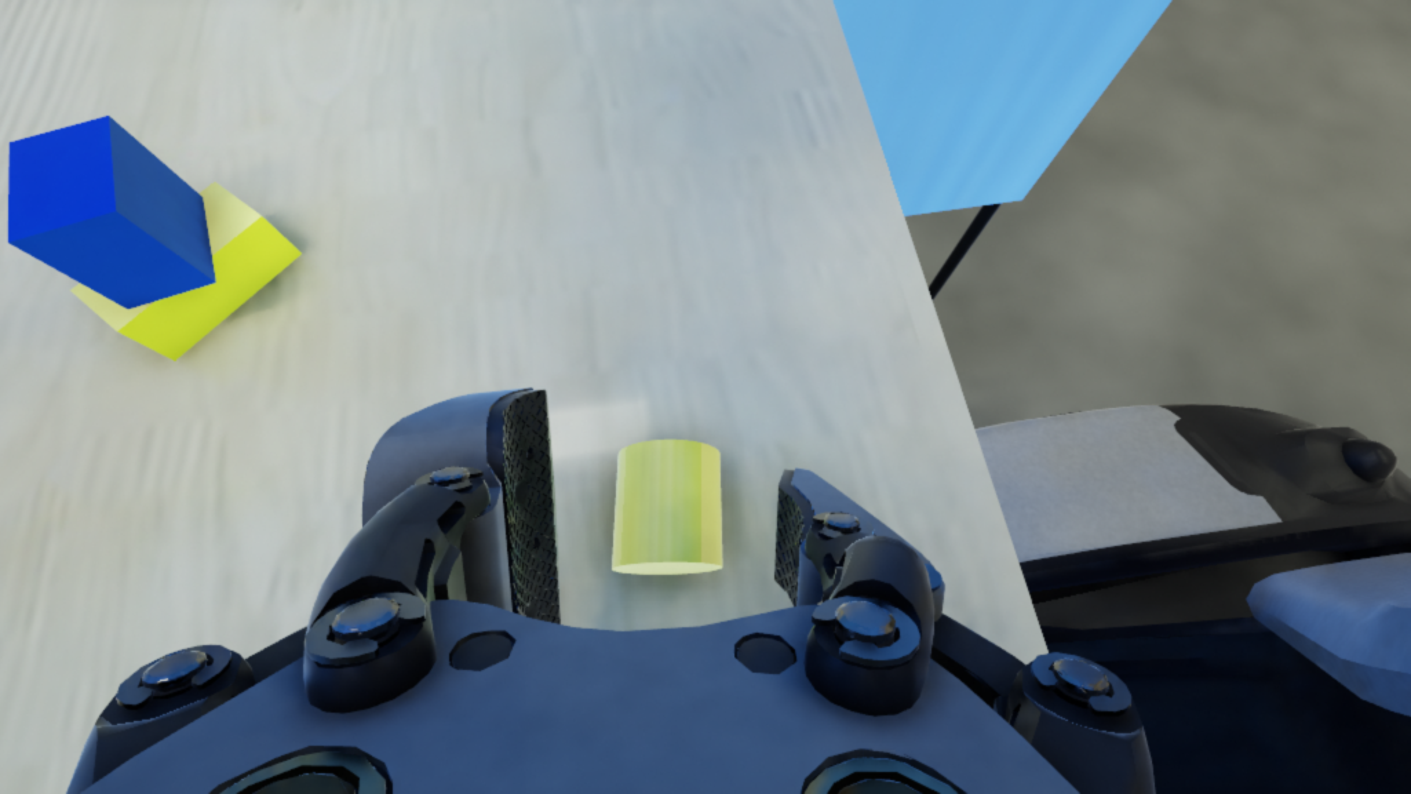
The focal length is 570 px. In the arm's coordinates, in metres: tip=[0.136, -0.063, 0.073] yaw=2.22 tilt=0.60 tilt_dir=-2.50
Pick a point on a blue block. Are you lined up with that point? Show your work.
Blue block: at (65, 197)
Going straight down, the gripper lands at: (672, 500)
Error right in the image: about -0.156 m
Error up in the image: about 0.072 m
Image right, in the arm's axes = (cos(yaw), sin(yaw)) = (cos(2.22), sin(2.22)) = (-0.605, 0.797)
Image up, in the arm's axes = (-sin(yaw), cos(yaw)) = (-0.797, -0.605)
Move = error right * image right + error up * image up = -0.156 * (-0.605, 0.797) + 0.072 * (-0.797, -0.605) = (0.037, -0.168) m
Target = tip + move = (0.136, -0.063) + (0.037, -0.168) = (0.173, -0.231) m
Distance to move = sqrt(0.037^2 + (-0.168)^2) = 0.172 m
Lined up (within 0.02 m)? 0.172 >= 0.02, so no
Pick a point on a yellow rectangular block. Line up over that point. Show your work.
Yellow rectangular block: at (250, 239)
Going straight down, the gripper lands at: (672, 500)
Error right in the image: about -0.140 m
Error up in the image: about 0.087 m
Image right, in the arm's axes = (cos(yaw), sin(yaw)) = (cos(2.22), sin(2.22)) = (-0.605, 0.797)
Image up, in the arm's axes = (-sin(yaw), cos(yaw)) = (-0.797, -0.605)
Move = error right * image right + error up * image up = -0.140 * (-0.605, 0.797) + 0.087 * (-0.797, -0.605) = (0.015, -0.164) m
Target = tip + move = (0.136, -0.063) + (0.015, -0.164) = (0.151, -0.227) m
Distance to move = sqrt(0.015^2 + (-0.164)^2) = 0.165 m
Lined up to begin with (within 0.02 m)? 0.165 >= 0.02, so no
